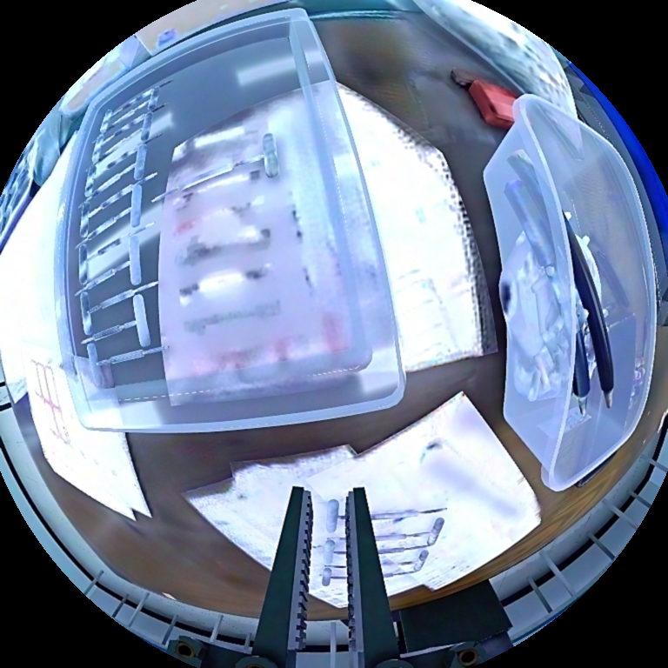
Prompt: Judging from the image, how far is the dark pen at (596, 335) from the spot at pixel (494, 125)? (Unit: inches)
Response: That's roughly 5.9 inches.

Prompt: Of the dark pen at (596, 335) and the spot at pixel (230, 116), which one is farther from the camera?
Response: The spot at pixel (230, 116), it's more distant.

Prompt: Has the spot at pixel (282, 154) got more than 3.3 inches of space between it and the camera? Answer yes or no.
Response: yes

